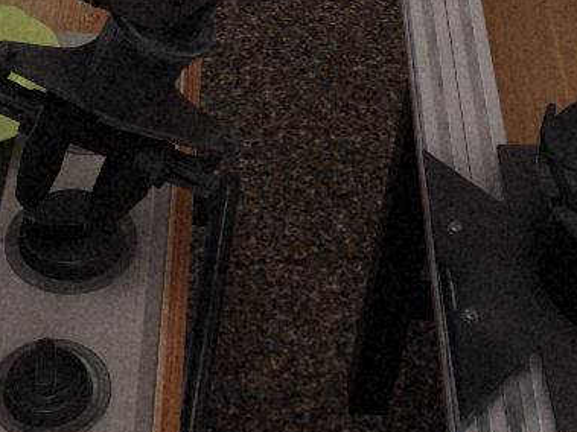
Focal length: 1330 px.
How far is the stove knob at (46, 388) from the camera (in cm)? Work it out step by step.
True size ≈ 3.5 cm
Opposite edges: (16, 419), (78, 357)
Size in pixels = √((78 - 16)² + (419 - 357)²) = 88 px
Depth = focal length · true size / size in pixels = 1330 · 3.5 / 88 = 52.9 cm
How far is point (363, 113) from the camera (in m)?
1.448
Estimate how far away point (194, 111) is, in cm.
51.7
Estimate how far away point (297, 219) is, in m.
1.334
